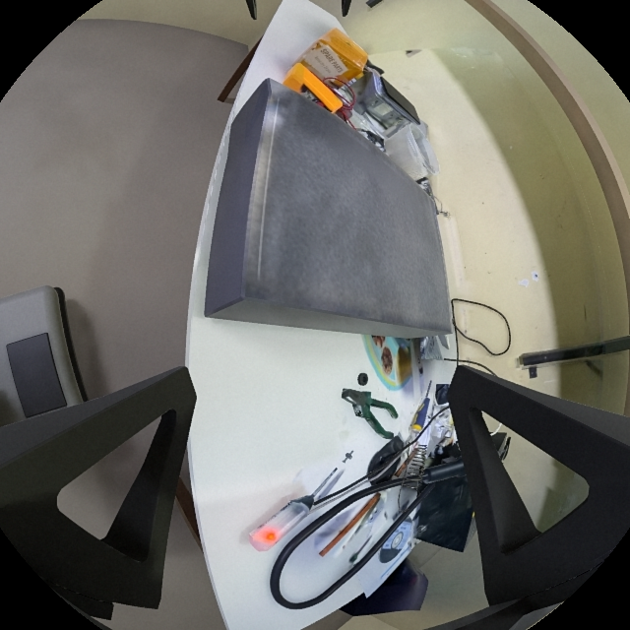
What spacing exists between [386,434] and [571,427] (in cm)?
38.0

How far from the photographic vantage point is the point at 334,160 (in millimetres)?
241

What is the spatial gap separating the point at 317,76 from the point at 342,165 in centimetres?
39.0

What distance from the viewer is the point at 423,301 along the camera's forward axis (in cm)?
32.0

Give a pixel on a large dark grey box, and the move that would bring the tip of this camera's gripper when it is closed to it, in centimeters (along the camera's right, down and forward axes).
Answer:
[325,251], offset (0.6, -7.5, 13.1)

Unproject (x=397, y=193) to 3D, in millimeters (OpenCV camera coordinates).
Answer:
(114, -168, 323)

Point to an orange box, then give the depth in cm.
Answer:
(324, 60), 35.8 cm

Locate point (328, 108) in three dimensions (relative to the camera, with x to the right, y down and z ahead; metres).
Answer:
(0.024, -0.371, 0.369)

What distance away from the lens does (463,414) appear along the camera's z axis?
0.07 m

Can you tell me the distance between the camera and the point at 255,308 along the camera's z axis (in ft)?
0.61

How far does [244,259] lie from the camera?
16.4 cm

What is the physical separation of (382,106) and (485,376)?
26.51 inches

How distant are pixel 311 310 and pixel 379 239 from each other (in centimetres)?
13.0

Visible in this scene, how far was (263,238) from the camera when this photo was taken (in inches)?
6.82

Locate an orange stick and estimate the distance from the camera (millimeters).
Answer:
[331,543], 278 millimeters

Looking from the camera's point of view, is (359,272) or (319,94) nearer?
(359,272)

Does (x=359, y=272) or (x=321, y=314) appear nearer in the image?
(x=321, y=314)

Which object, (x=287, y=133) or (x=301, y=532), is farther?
(x=301, y=532)

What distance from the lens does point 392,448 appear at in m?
0.39

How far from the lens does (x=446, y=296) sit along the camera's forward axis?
1.251 ft
